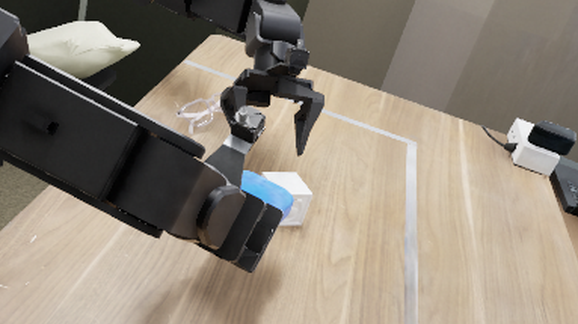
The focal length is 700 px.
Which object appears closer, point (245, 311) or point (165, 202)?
point (165, 202)

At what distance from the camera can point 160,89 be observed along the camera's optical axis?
1190 mm

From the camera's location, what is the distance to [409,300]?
87.6 cm

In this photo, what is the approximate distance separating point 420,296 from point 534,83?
1.87 meters

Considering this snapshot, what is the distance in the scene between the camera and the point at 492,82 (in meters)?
2.58

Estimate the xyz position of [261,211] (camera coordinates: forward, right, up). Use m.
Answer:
(0.650, -0.026, -0.047)

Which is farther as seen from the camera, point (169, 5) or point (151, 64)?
point (151, 64)

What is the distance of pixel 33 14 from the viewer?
2.30 metres

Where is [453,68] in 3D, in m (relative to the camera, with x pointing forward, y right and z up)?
(2.583, 0.598, 0.342)

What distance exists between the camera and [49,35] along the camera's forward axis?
84.53 inches

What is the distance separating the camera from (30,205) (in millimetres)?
807

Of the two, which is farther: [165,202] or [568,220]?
[568,220]

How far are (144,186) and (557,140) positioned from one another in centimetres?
103.8

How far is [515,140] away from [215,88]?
60.8 cm

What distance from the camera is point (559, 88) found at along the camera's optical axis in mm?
2552

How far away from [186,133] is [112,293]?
1.318 feet

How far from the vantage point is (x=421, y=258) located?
38.23 inches
